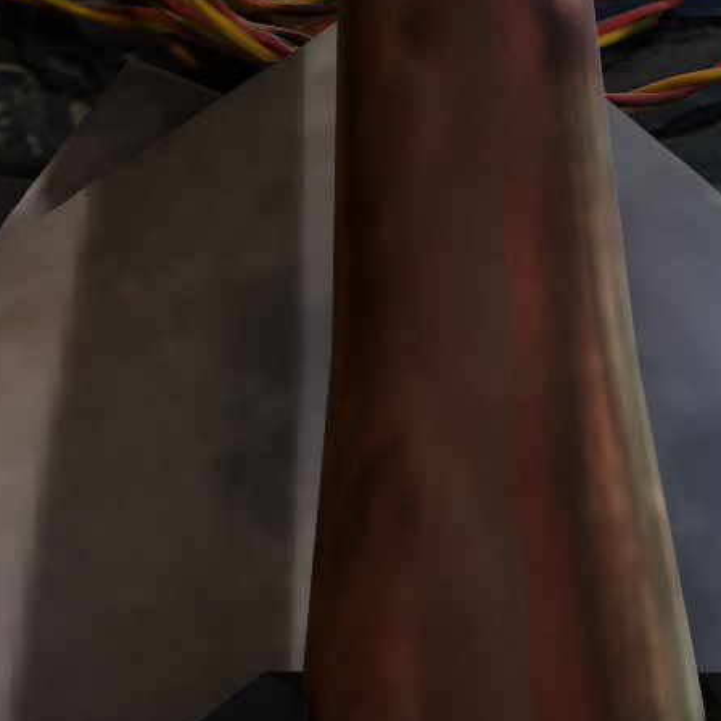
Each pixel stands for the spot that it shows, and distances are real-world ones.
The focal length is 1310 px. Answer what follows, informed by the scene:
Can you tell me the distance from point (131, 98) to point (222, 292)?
0.188ft

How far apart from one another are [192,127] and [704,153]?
13.1 centimetres

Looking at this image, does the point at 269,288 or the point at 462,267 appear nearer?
the point at 462,267

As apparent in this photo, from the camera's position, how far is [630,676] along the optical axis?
9.4 cm

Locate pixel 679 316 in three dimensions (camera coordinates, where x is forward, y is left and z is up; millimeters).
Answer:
(179, -44, 6)

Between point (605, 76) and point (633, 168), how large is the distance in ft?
0.344

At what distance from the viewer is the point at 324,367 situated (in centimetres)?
17.4

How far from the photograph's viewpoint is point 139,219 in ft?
0.607

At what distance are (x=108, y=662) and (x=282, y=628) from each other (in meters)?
0.021

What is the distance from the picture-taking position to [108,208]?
0.610 feet

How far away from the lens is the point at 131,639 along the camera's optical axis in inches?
6.13

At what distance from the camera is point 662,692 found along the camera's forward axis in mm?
94

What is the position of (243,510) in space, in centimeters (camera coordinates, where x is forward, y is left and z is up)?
(16.4, 1.5, -1.9)

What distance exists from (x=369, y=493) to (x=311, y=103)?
10.7cm

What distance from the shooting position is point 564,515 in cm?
9.8

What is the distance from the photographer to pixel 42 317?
0.581ft

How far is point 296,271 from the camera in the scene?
0.181 metres

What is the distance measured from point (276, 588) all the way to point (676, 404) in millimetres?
58

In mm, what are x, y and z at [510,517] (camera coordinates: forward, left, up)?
(98, -11, -12)
